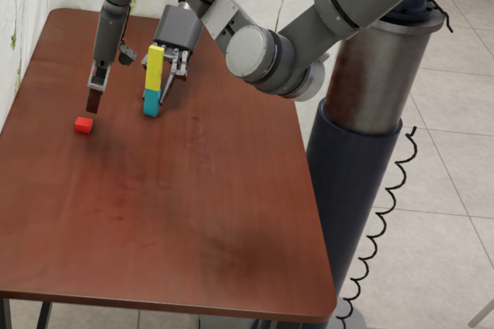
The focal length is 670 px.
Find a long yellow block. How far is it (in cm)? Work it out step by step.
Pixel: (158, 52)
Endpoints: (152, 90), (156, 46)
Size in pixels = √((156 − 152)² + (90 − 46)²) = 44 px
True size ≈ 9.0 cm
Depth = focal length × true size ÷ size in pixels = 670 × 9.0 ÷ 44 = 137.0 cm
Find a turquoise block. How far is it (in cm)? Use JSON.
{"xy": [151, 99], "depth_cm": 135.6}
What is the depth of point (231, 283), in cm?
103.9
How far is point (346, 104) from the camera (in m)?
1.317
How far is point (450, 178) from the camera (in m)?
2.679
